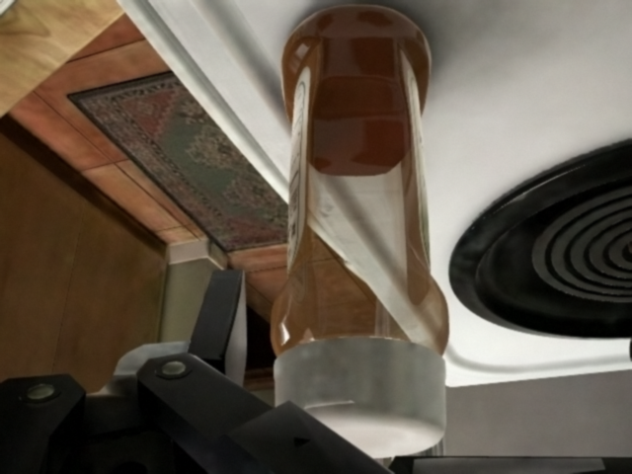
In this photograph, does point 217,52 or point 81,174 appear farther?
point 81,174

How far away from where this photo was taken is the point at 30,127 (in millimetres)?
1750

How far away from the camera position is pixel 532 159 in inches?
13.52

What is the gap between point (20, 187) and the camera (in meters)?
1.685

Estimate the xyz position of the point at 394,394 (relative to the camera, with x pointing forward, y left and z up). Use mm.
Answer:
(201, -22, -44)

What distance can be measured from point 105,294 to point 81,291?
0.310 ft

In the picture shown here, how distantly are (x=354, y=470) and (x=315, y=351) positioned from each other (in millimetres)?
125

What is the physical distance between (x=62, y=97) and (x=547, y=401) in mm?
1288

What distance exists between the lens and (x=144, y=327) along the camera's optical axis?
6.734 ft

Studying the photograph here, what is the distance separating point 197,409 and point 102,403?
0.061 ft

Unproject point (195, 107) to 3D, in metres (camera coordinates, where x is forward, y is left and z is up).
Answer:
(1.661, 0.277, 0.298)

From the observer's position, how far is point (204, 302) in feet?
0.449

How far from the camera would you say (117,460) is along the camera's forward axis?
0.106 meters

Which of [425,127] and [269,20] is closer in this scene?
[269,20]

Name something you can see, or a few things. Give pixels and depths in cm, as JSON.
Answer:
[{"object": "ketchup bottle", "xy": [356, 265], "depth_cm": 20.7}]

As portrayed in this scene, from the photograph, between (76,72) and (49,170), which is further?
(49,170)

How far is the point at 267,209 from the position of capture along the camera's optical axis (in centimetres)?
205.8

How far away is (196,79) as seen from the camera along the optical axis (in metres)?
0.384
